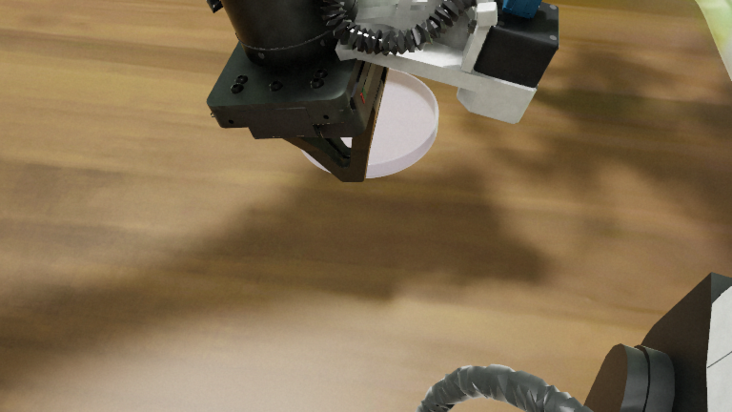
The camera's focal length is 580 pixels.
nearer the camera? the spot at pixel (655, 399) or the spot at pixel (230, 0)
Going with the spot at pixel (655, 399).

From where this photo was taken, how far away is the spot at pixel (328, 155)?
Roughly 324 millimetres.

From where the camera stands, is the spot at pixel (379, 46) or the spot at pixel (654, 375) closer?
That would be the spot at pixel (654, 375).

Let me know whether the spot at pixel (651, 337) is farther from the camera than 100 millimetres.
Yes

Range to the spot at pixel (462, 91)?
It's roughly 266 millimetres from the lens.

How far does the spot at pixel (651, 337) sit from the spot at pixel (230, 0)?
They're about 205 millimetres apart.

